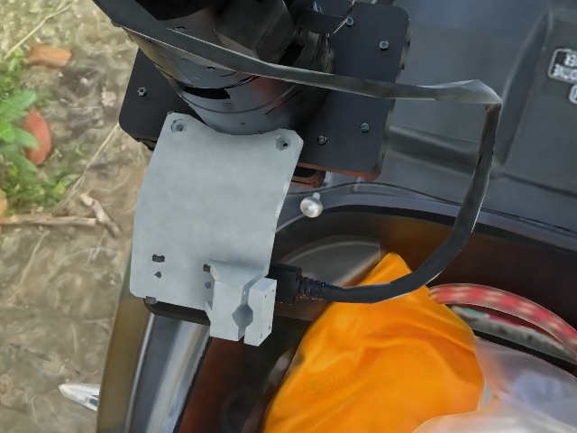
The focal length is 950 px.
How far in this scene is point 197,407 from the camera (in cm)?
48.7

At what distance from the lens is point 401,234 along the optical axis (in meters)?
0.498

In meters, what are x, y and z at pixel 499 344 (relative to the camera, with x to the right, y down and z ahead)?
(0.117, 0.071, 0.527)

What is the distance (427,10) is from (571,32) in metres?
0.074

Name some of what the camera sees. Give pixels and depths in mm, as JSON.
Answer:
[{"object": "screw", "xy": [311, 205], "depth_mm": 469}, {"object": "red cord", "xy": [542, 326], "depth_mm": 493}]

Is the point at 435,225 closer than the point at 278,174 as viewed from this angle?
No

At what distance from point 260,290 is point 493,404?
17.7cm

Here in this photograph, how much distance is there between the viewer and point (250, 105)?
31.2cm

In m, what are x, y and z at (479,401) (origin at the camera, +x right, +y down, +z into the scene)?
(0.094, 0.092, 0.468)

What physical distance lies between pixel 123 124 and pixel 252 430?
23.0cm

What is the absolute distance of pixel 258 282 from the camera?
0.320 meters

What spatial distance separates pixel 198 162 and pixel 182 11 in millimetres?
100

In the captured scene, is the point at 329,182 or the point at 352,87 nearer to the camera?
the point at 352,87

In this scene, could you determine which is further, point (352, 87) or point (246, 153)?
point (246, 153)

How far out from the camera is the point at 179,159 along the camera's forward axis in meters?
0.343

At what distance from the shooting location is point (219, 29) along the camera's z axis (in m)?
0.248

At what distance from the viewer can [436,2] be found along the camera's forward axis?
1.623ft

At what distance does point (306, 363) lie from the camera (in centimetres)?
51.1
